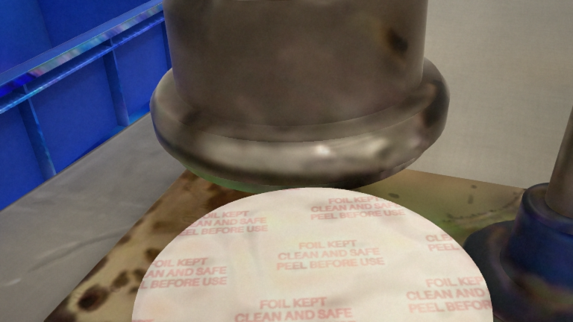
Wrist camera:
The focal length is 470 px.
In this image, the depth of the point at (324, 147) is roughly 15.6 cm.
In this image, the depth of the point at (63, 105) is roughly 46.5 cm.
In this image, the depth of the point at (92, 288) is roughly 23.8 cm.
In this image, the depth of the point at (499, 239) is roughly 23.6 cm.
